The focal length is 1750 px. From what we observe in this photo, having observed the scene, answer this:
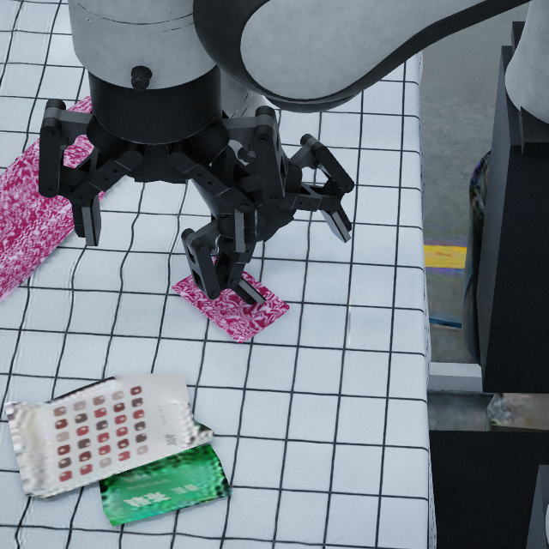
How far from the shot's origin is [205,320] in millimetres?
1453

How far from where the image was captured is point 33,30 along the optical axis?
5.617 feet

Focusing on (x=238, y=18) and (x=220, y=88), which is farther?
(x=220, y=88)

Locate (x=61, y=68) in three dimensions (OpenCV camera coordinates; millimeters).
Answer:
(-204, -198, 1673)

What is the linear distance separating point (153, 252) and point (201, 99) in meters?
0.541

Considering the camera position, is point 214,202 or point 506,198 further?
point 506,198

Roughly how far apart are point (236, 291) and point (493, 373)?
1.596ft

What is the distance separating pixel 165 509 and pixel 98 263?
10.54 inches

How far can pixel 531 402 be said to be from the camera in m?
2.199

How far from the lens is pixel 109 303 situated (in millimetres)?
1467

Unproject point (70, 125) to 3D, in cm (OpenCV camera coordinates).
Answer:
(-11.9, -8.7, 102.2)

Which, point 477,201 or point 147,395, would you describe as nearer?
point 147,395

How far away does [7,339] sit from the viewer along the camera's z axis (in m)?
1.442

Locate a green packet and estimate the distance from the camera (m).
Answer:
[159,488], 1.334 m

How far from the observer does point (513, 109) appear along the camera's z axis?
1.625 meters

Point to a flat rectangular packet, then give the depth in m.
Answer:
(123, 438), 1.365 m

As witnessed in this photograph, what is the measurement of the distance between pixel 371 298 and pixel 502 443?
646 millimetres

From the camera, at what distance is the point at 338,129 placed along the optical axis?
5.273ft

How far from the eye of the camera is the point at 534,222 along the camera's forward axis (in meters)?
1.666
